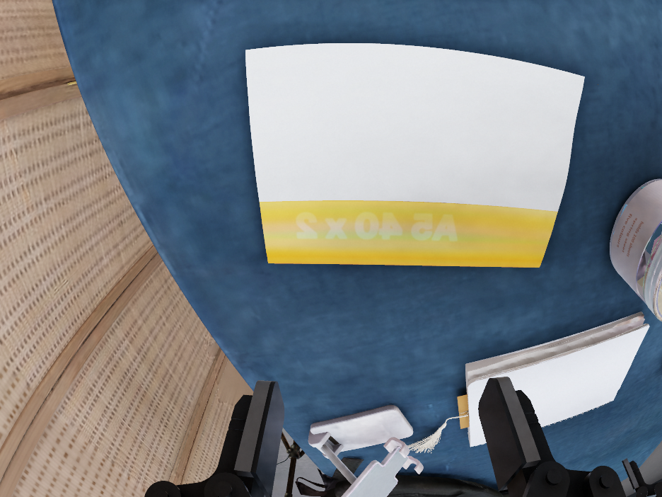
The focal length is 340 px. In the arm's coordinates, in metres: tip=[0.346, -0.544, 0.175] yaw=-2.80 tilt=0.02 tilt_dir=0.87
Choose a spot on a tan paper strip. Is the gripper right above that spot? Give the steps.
Tan paper strip: at (463, 398)
Going straight down, the gripper lands at: (374, 234)
Offset right in the image ~ 0.097 m
Offset up in the image ~ -0.180 m
Image right, in the arm's axes = (cos(yaw), sin(yaw)) = (cos(-2.80), sin(-2.80)) = (-0.942, -0.335)
Image up, in the arm's axes = (-sin(yaw), cos(yaw)) = (0.335, -0.942)
Move = offset right * image right + offset up * image up = 0.097 * (-0.942, -0.335) + (-0.180) * (0.335, -0.942) = (-0.152, 0.137) m
Goal = tip + move = (0.346, -0.544) + (-0.152, 0.137) = (0.194, -0.407) m
Length of the move = sqrt((-0.152)**2 + 0.137**2) = 0.205 m
Lined up (within 0.02 m)? 0.205 >= 0.02, so no
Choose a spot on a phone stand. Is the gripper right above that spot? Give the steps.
Phone stand: at (366, 425)
Going straight down, the gripper lands at: (374, 234)
Offset right in the image ~ -0.003 m
Offset up in the image ~ -0.229 m
Image right, in the arm's axes = (cos(yaw), sin(yaw)) = (cos(-2.80), sin(-2.80)) = (-0.942, -0.335)
Image up, in the arm's axes = (-sin(yaw), cos(yaw)) = (0.335, -0.942)
Move = offset right * image right + offset up * image up = -0.003 * (-0.942, -0.335) + (-0.229) * (0.335, -0.942) = (-0.074, 0.217) m
Goal = tip + move = (0.346, -0.544) + (-0.074, 0.217) = (0.272, -0.327) m
Length of the move = sqrt((-0.074)**2 + 0.217**2) = 0.229 m
Lined up (within 0.02 m)? 0.229 >= 0.02, so no
